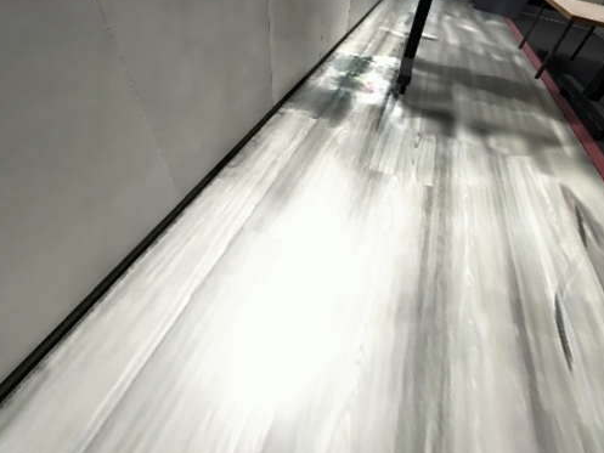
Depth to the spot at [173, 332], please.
58.8 centimetres

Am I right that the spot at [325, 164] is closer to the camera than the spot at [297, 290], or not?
no

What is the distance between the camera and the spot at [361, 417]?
49.9 centimetres

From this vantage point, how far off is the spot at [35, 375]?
56.4 centimetres

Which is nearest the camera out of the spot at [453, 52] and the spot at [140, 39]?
the spot at [140, 39]

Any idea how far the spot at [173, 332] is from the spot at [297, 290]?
21.6 centimetres

